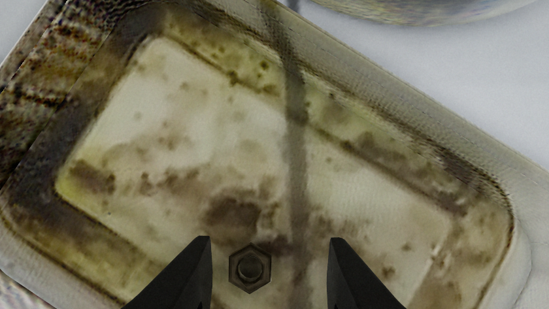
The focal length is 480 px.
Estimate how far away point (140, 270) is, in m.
0.150
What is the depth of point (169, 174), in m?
0.153
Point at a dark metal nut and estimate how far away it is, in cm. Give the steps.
Pixel: (249, 250)
Edges: (249, 293), (250, 242)
Size in the image = sqrt((250 - 249)^2 + (293 - 242)^2) = 51 px
Actual size ≈ 1.5 cm
Depth = focal length * actual size / size in the image = 480 * 1.5 / 51 = 14.1 cm
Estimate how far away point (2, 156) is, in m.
0.147
